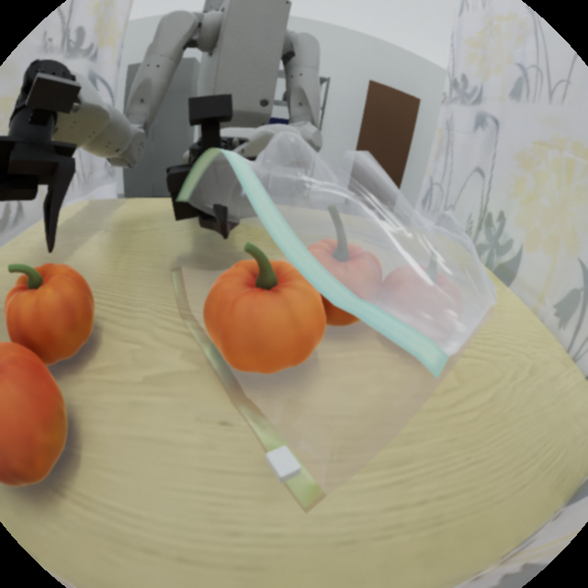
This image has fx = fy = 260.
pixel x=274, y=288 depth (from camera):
15.6cm
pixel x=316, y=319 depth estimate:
15.2cm
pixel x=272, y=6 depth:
39.5cm
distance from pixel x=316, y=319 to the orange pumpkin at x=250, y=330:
4.1cm
